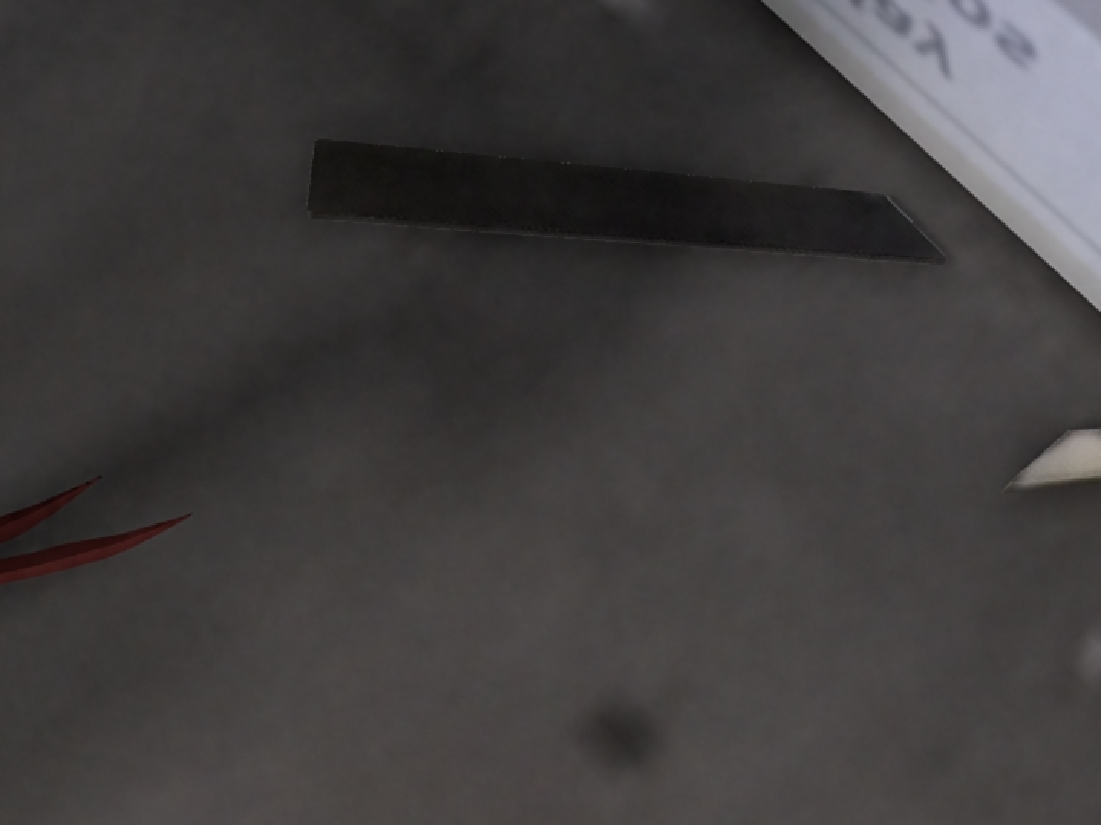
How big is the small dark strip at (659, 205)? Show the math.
Physical size: about 10.0 cm
Endpoints: (309, 178), (915, 225)
Size in the image = sqrt((915 - 309)^2 + (225 - 178)^2) = 608 px
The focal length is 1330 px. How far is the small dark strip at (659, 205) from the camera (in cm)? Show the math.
Distance from the camera = focal length * physical size / size in the image = 1330 * 10.0 / 608 = 21.9 cm
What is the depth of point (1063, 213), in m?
0.21
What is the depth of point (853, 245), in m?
0.22
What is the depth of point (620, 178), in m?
0.22
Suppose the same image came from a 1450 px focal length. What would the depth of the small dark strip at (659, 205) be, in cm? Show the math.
Distance from the camera = focal length * physical size / size in the image = 1450 * 10.0 / 608 = 23.8 cm
